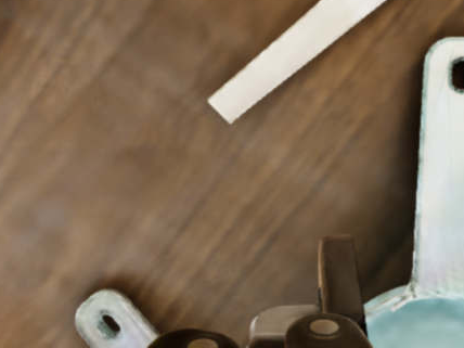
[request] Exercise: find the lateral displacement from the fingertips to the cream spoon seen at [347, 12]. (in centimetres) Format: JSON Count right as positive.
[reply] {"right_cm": -1.7}
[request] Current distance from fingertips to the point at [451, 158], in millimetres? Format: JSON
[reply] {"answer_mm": 65}
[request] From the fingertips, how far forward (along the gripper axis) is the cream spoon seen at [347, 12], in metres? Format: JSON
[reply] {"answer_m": 0.068}
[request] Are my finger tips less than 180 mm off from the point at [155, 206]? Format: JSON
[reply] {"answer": true}
